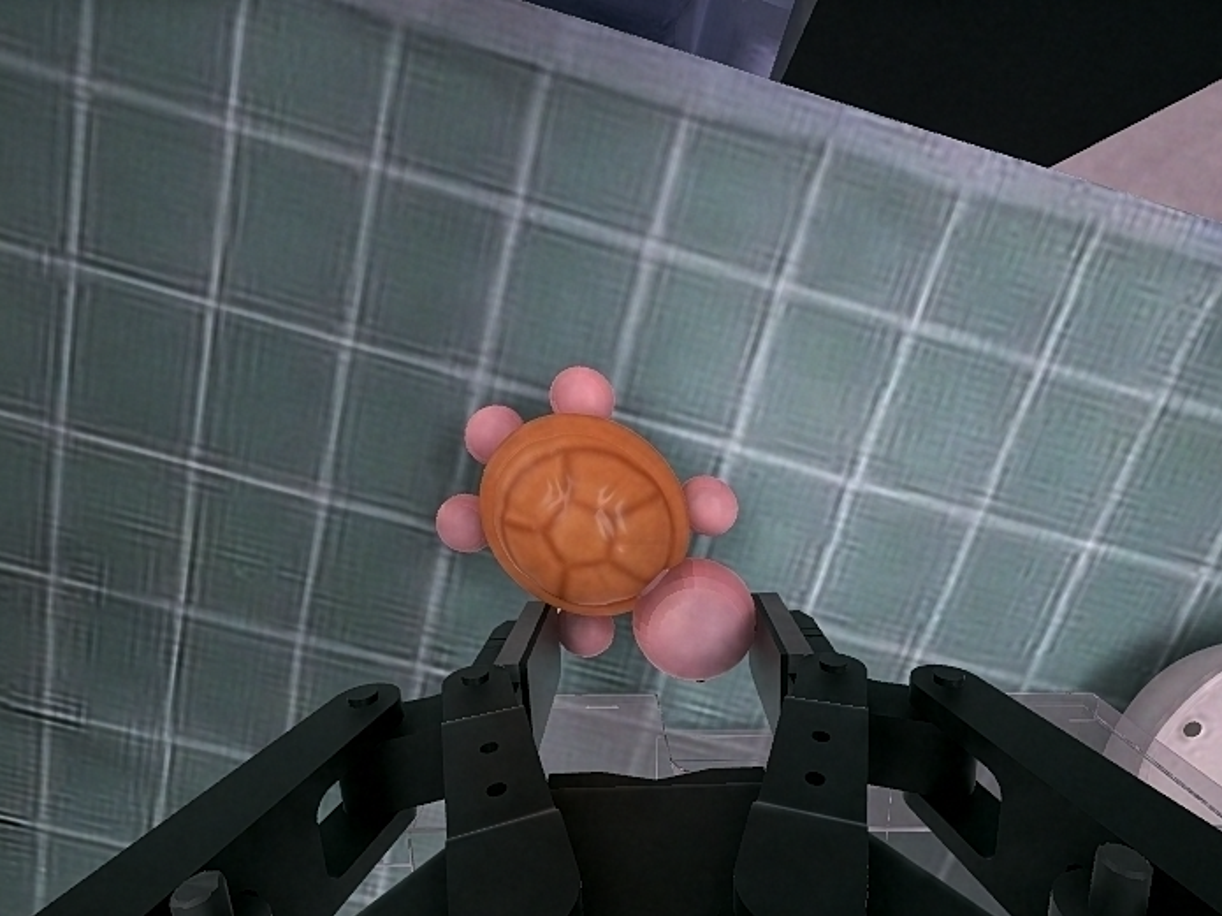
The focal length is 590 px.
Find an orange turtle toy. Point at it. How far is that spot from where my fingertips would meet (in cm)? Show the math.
Where the fingertips would meet: pixel (654, 638), depth ≈ 15.1 cm
Orange turtle toy: pixel (570, 533), depth ≈ 12.7 cm
Ahead = object depth − fingertip depth = 12.7 − 15.1 = -2.4 cm
Right of the fingertips ≈ -1.8 cm
Down from the fingertips ≈ -2.8 cm
Distance = √(ahead² + right² + down²) = √((-2.4)² + (-1.8)² + (-2.8)²) = 4.1 cm
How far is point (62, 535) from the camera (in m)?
0.184
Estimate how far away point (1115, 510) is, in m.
0.182
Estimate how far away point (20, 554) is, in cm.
18.5
